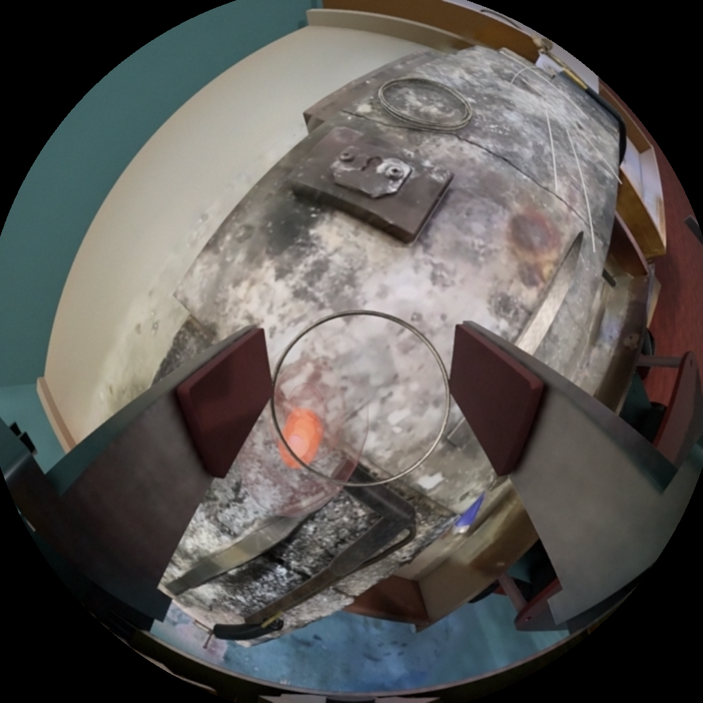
* **more remote of the brown block at pixel (347, 174) and the spot at (363, 601):** the spot at (363, 601)
* **the silver wire ring at pixel (420, 461) distance from viewpoint:** 8.2 cm
* **depth reading for the spot at (470, 537):** 32.4 cm
